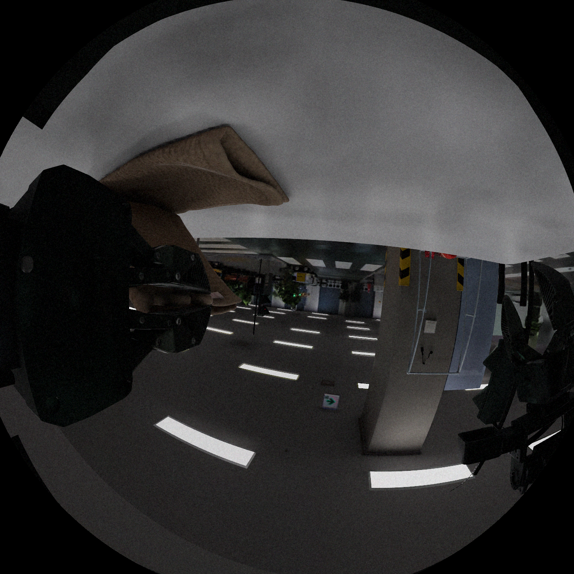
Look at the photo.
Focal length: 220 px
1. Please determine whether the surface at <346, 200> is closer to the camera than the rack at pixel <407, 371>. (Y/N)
Y
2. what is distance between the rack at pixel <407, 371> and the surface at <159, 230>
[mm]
1989 millimetres
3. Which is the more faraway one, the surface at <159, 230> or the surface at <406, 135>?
The surface at <159, 230>
